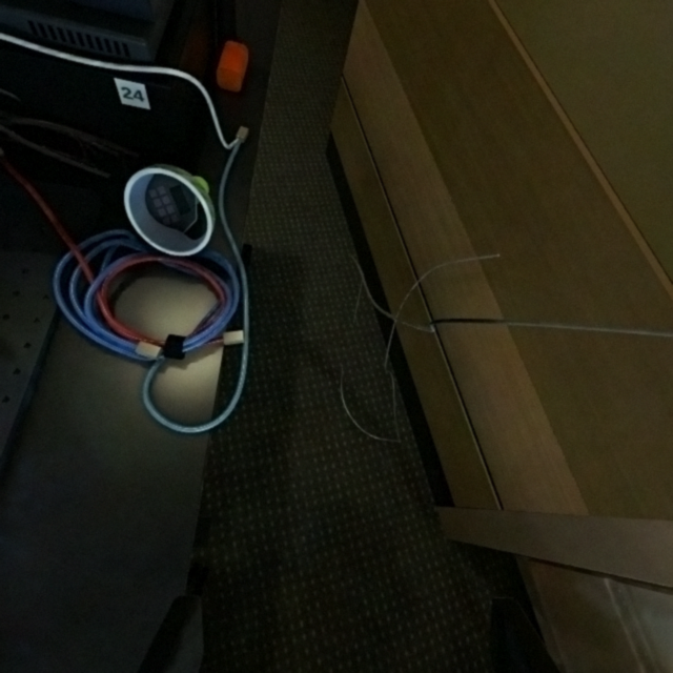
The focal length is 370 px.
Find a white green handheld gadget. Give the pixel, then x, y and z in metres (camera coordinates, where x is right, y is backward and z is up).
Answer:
(166, 217), at (-0.189, -0.412, 0.133)

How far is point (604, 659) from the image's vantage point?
0.833 metres

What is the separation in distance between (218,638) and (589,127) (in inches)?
50.14

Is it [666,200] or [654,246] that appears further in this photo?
[666,200]

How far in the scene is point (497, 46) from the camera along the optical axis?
641mm

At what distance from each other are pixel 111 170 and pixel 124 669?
49.6 cm

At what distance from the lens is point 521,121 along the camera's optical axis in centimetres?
61.9

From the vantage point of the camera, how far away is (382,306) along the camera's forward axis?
4.137 ft

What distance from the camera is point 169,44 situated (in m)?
0.411

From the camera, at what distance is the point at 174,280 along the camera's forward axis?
16.19 inches

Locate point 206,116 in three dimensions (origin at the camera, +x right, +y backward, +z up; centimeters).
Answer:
(-18.1, -51.5, 30.7)

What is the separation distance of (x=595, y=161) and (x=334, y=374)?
0.857m

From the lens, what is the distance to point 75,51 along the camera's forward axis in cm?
37.6

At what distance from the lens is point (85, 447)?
33.1cm

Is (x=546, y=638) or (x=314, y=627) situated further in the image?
(x=546, y=638)

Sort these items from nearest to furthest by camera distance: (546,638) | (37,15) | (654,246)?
(37,15)
(654,246)
(546,638)

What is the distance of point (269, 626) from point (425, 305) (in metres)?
0.898

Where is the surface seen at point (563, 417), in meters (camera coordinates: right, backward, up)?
(0.385, -0.628, -0.139)
